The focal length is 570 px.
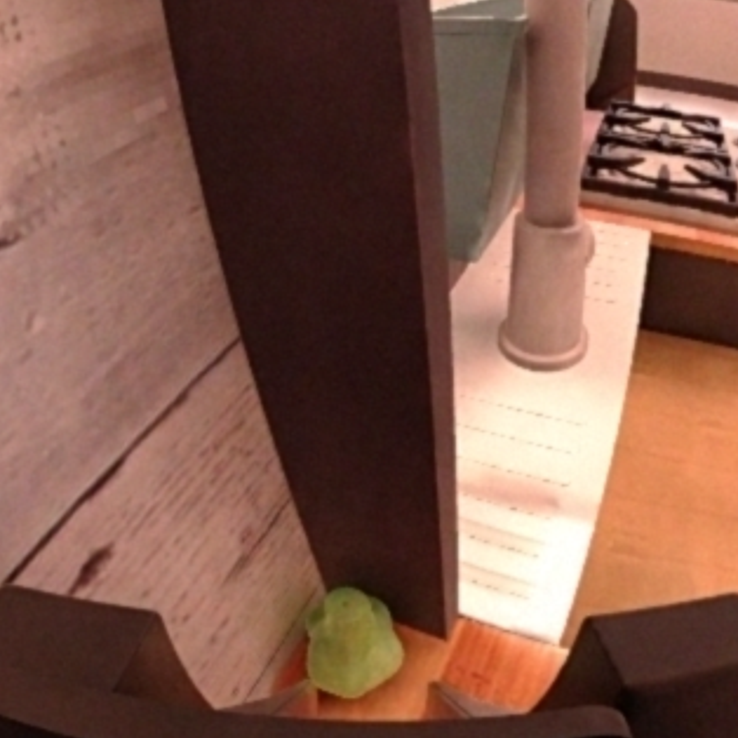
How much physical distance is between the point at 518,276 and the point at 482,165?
0.06m

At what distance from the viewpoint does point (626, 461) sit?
344mm

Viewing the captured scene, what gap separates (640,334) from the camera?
0.43 meters

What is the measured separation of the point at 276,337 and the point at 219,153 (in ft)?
0.13

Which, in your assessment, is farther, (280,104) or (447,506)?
(447,506)

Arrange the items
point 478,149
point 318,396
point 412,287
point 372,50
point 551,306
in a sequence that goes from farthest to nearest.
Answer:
1. point 551,306
2. point 478,149
3. point 318,396
4. point 412,287
5. point 372,50

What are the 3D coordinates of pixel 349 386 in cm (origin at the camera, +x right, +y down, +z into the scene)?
(-0.4, 0.4, 11.4)

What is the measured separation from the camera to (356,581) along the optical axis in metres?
0.18

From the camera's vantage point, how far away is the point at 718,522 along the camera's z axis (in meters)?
0.29

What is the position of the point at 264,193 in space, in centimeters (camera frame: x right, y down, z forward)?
(-1.8, -3.0, 9.3)

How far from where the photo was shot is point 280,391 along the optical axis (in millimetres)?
127

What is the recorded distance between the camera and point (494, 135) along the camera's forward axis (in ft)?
0.73

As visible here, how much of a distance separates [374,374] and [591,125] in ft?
1.97

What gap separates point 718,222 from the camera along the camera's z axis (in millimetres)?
363

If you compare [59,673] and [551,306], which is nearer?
[59,673]

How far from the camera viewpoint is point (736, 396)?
363mm

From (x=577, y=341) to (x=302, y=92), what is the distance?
0.23 m
